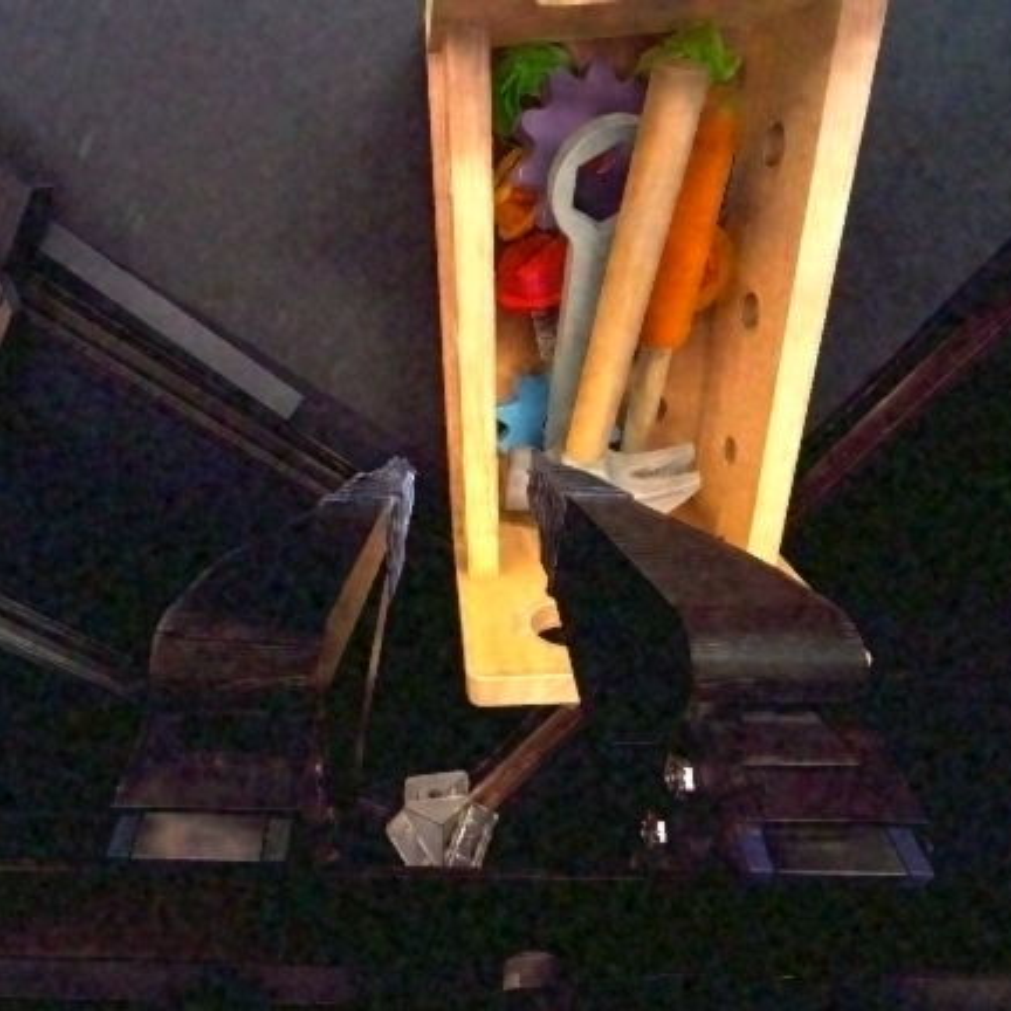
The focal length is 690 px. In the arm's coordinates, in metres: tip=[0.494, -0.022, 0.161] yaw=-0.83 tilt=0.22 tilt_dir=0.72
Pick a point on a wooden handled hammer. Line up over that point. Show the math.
Wooden handled hammer: pixel (672, 92)
Going straight down, the gripper lands at: (449, 320)
Offset right in the picture ≈ 0.053 m
Offset up in the picture ≈ 0.076 m
Picture right, in the arm's axes = (cos(yaw), sin(yaw)) = (cos(-0.83), sin(-0.83)) = (0.675, -0.738)
Picture up, in the arm's axes = (-sin(yaw), cos(yaw)) = (0.738, 0.675)
Move = offset right × picture right + offset up × picture up = 0.053 × (0.675, -0.738) + 0.076 × (0.738, 0.675) = (0.092, 0.012) m
New position = tip + move = (0.494, -0.022) + (0.092, 0.012) = (0.586, -0.010) m
Length of the move = √(0.092² + 0.012²) = 0.093 m
Lined up already (within 0.02 m)? 0.093 ≥ 0.02, so no
